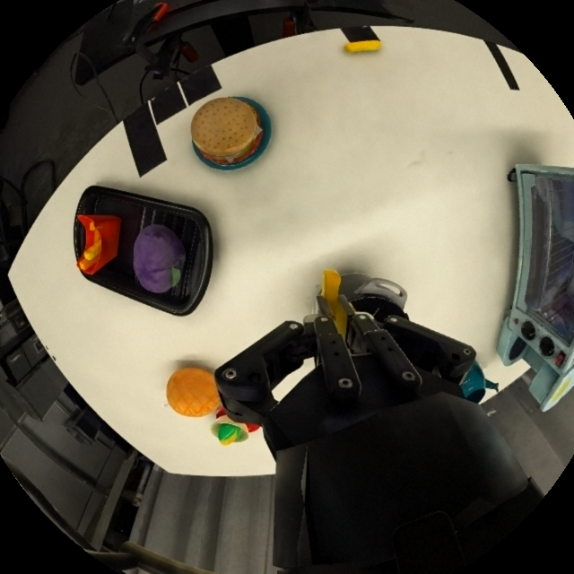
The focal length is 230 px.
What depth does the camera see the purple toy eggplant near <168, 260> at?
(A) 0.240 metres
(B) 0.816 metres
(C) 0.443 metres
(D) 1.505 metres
(A)
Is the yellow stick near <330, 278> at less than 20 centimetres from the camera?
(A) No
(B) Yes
(B)
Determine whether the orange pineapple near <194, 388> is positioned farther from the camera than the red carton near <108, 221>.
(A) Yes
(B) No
(A)
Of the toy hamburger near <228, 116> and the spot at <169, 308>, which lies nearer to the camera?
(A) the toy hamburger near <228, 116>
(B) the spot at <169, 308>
(A)
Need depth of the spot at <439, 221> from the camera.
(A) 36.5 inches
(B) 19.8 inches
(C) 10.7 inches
(C)
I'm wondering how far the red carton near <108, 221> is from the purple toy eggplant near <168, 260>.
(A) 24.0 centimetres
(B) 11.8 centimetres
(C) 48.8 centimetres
(B)
